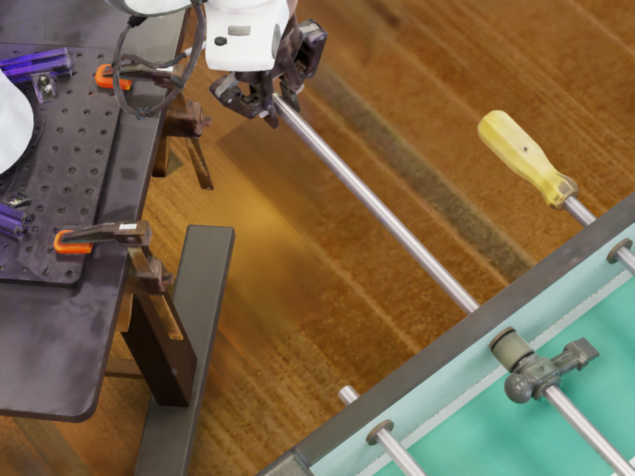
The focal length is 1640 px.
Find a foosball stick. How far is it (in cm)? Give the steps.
Pixel: (523, 153)
Opposite edges: (527, 180), (548, 159)
Size in pixels = √((548 - 527)² + (180 - 159)²) = 30 px
Real size ≈ 3.0 cm
Depth = focal length × real size / size in pixels = 1640 × 3.0 / 30 = 164.0 cm
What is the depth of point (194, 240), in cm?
250.9
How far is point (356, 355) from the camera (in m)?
2.488
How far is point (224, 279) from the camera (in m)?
2.479
